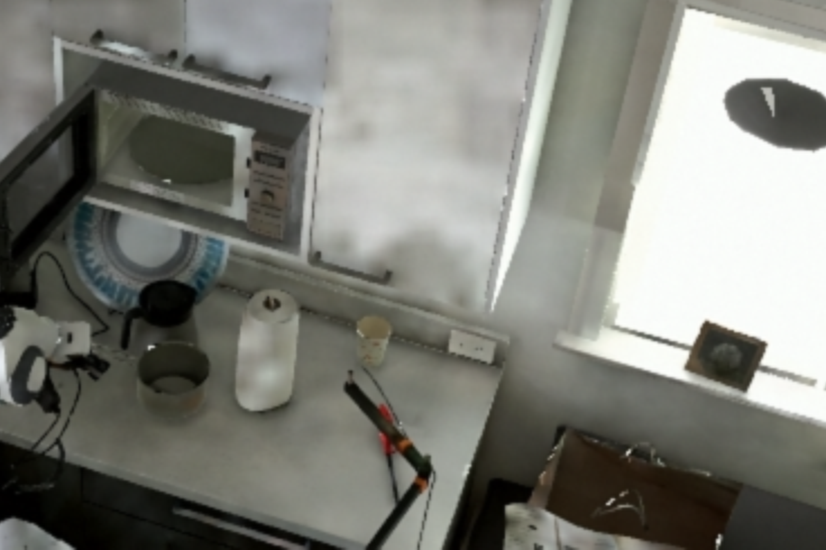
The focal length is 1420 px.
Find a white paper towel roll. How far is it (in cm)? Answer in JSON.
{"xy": [274, 360], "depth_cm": 329.5}
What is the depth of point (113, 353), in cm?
347.9
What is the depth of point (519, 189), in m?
2.940
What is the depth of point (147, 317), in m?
3.372
